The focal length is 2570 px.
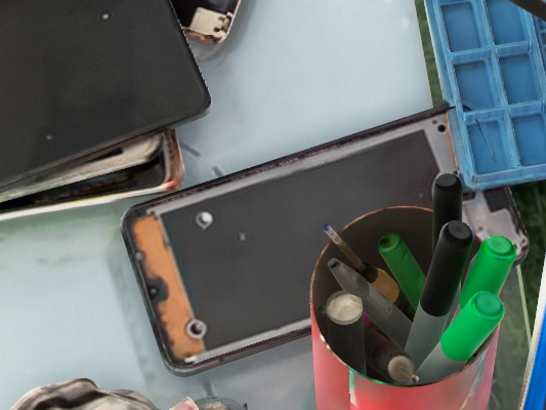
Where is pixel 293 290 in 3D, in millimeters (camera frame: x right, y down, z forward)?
(8, 34, 1006)

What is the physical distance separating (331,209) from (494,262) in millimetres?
164

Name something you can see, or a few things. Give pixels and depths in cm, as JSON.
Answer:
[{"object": "green rod", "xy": [399, 248], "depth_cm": 91.9}]

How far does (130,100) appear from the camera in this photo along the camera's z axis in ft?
3.342

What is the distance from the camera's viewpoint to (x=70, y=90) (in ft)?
3.348

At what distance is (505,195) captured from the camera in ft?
3.335

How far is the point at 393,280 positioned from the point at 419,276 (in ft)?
0.124

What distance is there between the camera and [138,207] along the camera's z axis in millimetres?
1020

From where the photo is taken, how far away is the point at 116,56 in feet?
3.366

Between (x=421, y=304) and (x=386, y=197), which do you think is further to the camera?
(x=386, y=197)

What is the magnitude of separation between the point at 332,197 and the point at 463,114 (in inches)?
2.45

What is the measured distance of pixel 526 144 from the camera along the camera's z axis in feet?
3.361

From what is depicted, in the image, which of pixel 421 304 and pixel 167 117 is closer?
pixel 421 304

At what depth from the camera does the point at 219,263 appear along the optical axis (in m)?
1.012

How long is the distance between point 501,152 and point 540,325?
0.075m

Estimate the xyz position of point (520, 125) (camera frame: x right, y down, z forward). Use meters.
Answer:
(0.099, -0.032, 1.028)

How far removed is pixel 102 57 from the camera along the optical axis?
102.6 centimetres

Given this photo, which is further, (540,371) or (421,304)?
(540,371)
